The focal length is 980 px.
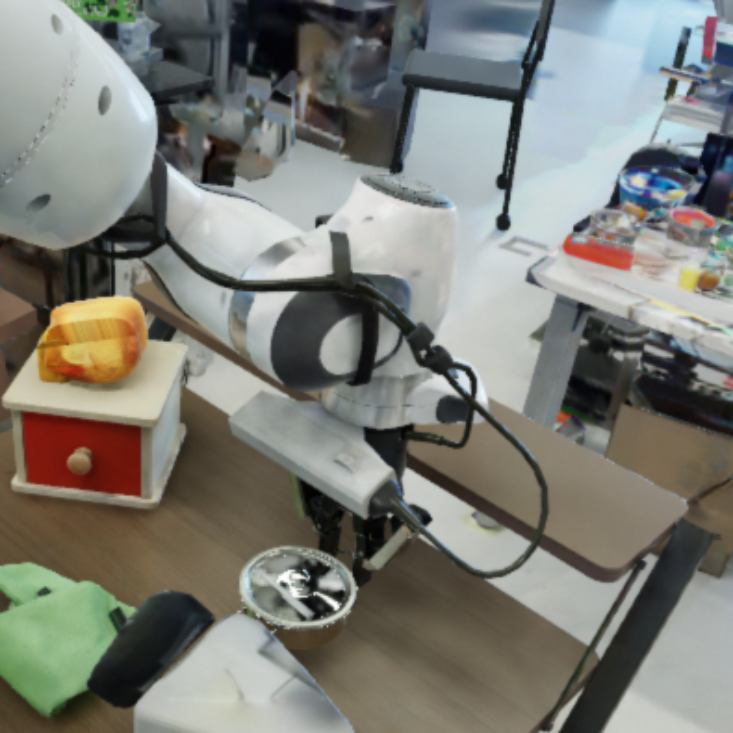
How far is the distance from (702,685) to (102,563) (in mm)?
1335

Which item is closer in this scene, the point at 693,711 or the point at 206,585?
the point at 206,585

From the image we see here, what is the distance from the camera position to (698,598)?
6.655 feet

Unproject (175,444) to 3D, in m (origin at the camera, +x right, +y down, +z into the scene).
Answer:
(-0.209, 0.085, 1.060)

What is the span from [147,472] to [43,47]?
23.11 inches

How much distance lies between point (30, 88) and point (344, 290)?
0.238 m

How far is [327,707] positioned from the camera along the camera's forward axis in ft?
2.034

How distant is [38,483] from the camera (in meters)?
0.967

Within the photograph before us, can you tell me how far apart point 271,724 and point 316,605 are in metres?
0.188

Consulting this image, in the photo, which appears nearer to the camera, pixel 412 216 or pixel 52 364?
pixel 412 216

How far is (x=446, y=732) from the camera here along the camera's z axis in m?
0.775

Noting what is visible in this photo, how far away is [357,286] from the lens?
60.4 cm

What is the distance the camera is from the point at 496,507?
0.834m

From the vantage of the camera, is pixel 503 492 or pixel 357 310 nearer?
pixel 357 310

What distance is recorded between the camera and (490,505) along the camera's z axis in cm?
83.8

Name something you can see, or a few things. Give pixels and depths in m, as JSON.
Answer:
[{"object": "silver pot", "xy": [294, 641], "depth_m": 0.774}, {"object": "wooden box", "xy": [78, 424], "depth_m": 0.929}, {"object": "green cloth", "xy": [56, 646], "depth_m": 0.761}, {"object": "white angular block", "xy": [244, 706], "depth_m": 0.613}]

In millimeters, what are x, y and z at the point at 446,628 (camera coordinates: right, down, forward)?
(73, 238, 879)

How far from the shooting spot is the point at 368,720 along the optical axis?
30.51 inches
